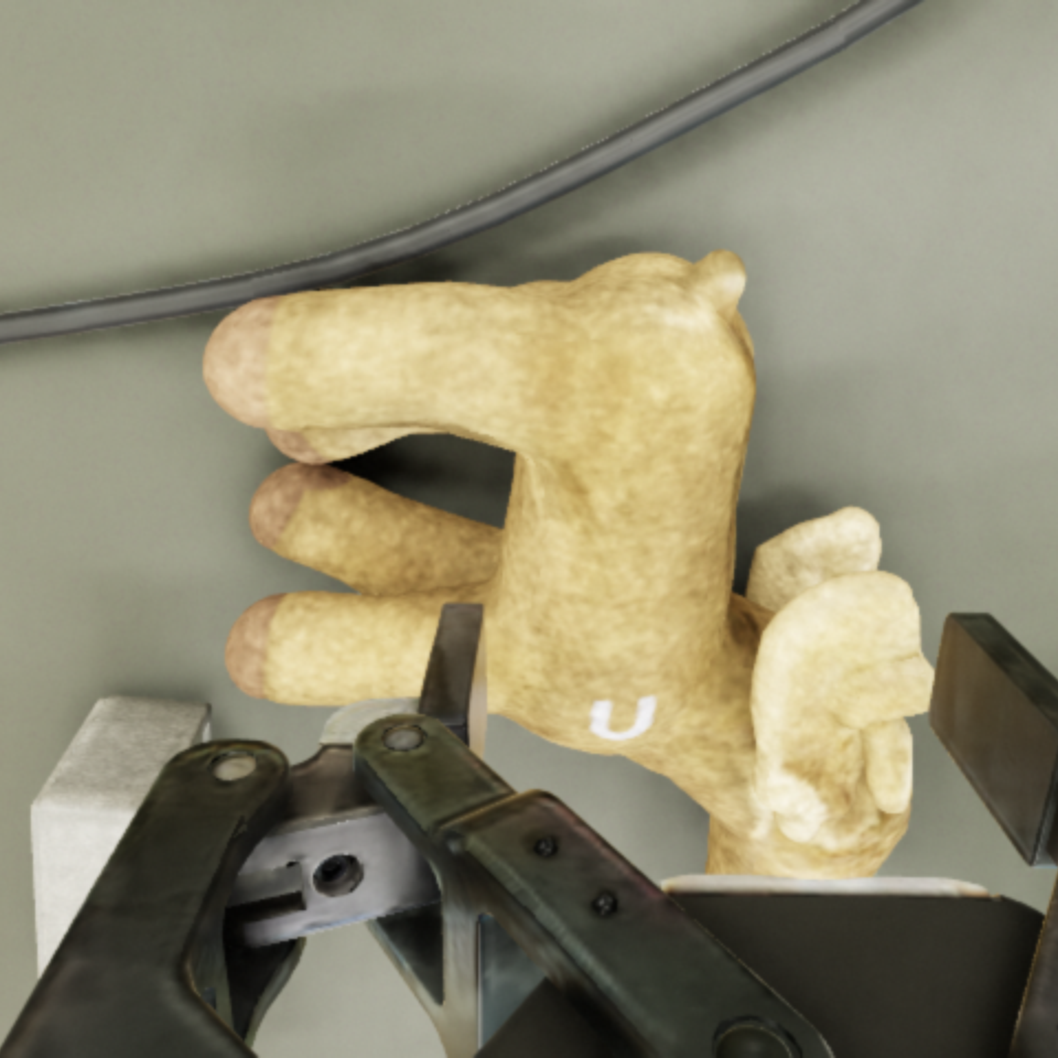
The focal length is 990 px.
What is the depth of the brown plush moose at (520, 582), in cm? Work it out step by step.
Actual size ≈ 14.8 cm
Edge pixels: (251, 604), (879, 555)
Apparent size = √((879 - 251)² + (604 - 555)²) = 630 px
Depth = focal length × actual size / apparent size = 990 × 14.8 / 630 = 23.3 cm
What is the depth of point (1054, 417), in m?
0.25
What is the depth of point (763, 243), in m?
0.23
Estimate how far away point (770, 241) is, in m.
0.23
